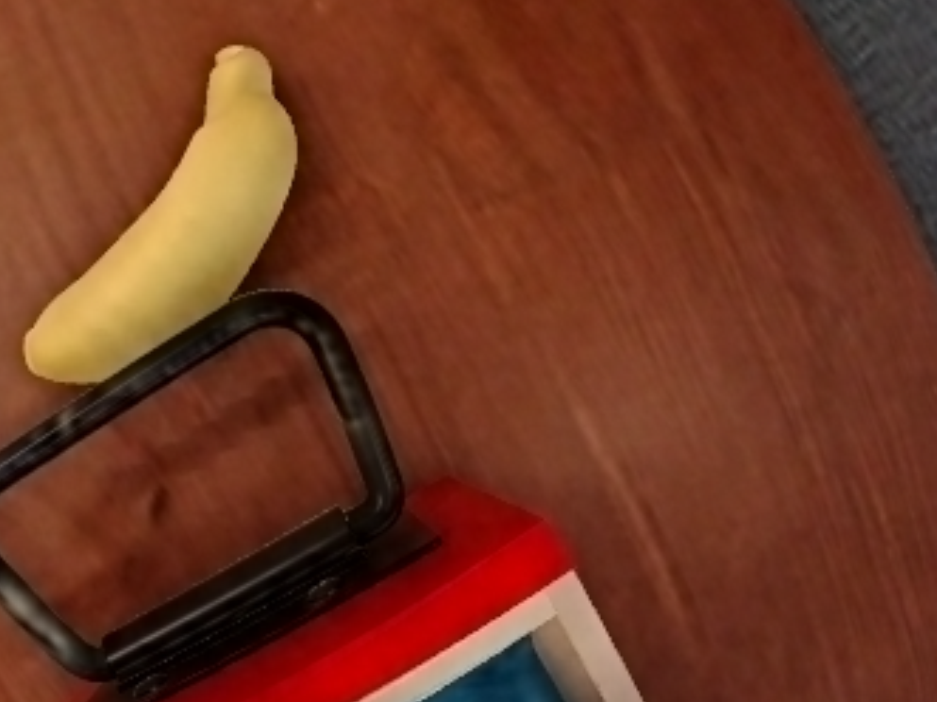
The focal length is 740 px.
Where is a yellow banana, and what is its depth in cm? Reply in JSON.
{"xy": [233, 225], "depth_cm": 16.7}
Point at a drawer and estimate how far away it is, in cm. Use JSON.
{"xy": [326, 626], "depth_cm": 12.0}
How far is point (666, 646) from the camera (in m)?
0.200
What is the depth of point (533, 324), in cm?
20.1
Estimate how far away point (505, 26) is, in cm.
20.5
